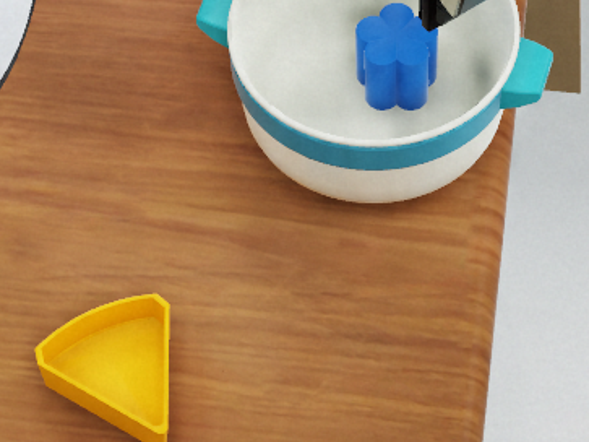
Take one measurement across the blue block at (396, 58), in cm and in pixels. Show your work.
True size ≈ 4.8 cm
Opposite edges: (396, 3), (396, 105)
Size in pixels = 105 − 3 = 102 px
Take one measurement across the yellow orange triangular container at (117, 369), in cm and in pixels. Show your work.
True size ≈ 5.6 cm
Opposite edges: (40, 369), (168, 369)
Size in pixels = 168 − 40 = 128 px
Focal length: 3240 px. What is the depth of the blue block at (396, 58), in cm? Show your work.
Depth = focal length × true size ÷ size in pixels = 3240 × 4.8 ÷ 102 = 152.5 cm
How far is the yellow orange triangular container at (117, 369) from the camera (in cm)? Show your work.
Depth = focal length × true size ÷ size in pixels = 3240 × 5.6 ÷ 128 = 141.8 cm
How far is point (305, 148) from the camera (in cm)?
144.6
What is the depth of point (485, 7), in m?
1.504
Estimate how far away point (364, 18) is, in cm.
150.1
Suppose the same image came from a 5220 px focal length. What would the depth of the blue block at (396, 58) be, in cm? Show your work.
Depth = focal length × true size ÷ size in pixels = 5220 × 4.8 ÷ 102 = 245.6 cm
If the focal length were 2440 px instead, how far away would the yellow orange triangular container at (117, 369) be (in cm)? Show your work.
Depth = focal length × true size ÷ size in pixels = 2440 × 5.6 ÷ 128 = 106.8 cm
